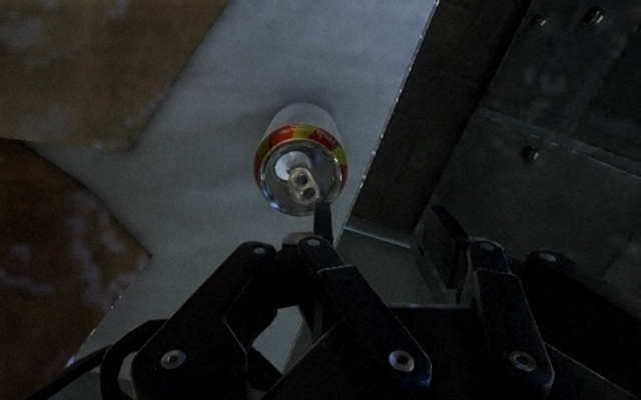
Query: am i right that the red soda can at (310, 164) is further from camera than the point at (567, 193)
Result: no
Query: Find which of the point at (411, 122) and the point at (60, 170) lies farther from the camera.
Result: the point at (411, 122)
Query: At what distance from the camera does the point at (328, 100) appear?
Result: ~337 mm
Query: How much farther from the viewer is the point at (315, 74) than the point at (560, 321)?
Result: ~204 mm
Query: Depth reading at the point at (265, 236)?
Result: ~391 mm
